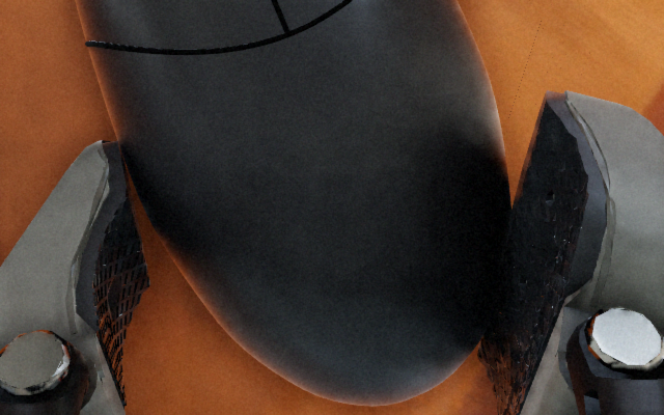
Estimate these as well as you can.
**Not the pixel distance, the real one: how far is pixel (584,139) from pixel (101,334)? No need to be exact.**
6 cm

**How far into the scene is pixel (485,111), counting from the camera? No need to be exact.**
12 cm

**What depth would a depth sensor at the camera report for pixel (377,97)? No need to be exact.**
11 cm

**Which is farther away in this picture, pixel (452,307) or pixel (101,334)?**
pixel (452,307)

**Could you estimate how far pixel (421,91) is from the camera? No need to be exact.**
11 cm

**I'd like the distance from the camera to pixel (129,53). No need to be exact.**
11 cm

**Please tell me the depth of pixel (584,139) as seen from the camera. No need to be exact.**
9 cm

**So how far is pixel (377,97) from pixel (485,111)? No need to be exact.**
2 cm

